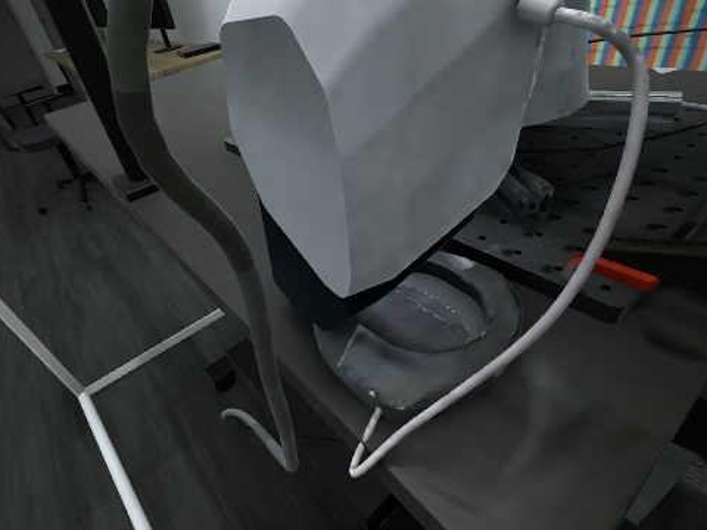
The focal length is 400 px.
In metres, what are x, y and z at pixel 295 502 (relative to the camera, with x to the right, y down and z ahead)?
(-0.153, 0.604, 0.999)

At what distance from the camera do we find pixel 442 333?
0.236 meters

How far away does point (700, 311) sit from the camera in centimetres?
23.7

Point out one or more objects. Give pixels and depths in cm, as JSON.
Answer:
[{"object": "white equipment", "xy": [360, 170], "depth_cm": 13.5}]

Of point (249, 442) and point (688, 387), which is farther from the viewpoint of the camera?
point (249, 442)

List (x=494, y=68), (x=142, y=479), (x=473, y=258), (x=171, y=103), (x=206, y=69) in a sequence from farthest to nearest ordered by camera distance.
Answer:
(x=142, y=479) > (x=206, y=69) > (x=171, y=103) > (x=473, y=258) > (x=494, y=68)

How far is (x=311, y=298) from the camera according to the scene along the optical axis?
22.0 centimetres

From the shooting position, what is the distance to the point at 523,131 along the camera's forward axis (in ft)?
1.353

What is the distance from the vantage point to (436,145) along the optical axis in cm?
14.1

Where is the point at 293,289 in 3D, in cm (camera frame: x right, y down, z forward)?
(-3.7, 1.5, 23.6)

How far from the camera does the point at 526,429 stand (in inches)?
7.56

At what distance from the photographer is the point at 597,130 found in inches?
15.58

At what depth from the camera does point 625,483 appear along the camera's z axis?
17.2 cm

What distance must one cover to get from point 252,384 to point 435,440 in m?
0.950

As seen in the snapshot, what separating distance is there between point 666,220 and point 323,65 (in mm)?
267

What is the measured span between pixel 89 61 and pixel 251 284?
418mm

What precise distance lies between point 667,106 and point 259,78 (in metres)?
0.374

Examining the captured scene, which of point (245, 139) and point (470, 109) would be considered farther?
point (245, 139)
